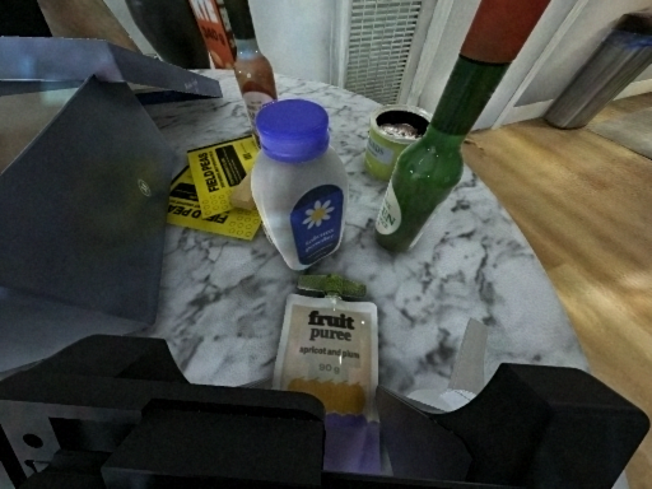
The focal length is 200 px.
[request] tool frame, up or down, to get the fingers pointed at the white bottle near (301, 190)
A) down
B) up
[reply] B
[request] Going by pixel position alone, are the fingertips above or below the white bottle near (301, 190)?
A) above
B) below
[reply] B
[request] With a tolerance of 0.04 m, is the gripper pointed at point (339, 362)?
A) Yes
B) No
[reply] A
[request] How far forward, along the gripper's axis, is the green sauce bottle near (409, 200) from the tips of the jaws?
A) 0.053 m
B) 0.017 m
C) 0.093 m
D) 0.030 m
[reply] A
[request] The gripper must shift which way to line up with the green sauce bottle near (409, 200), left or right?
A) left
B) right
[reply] B
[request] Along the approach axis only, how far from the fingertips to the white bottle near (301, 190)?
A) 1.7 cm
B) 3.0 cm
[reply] A
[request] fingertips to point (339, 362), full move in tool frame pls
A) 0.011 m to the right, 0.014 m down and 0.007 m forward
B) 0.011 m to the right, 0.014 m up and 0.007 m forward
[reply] B
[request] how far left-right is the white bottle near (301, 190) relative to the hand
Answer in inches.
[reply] 0.6 in to the left
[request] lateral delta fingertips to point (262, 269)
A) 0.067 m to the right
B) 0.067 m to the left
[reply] B
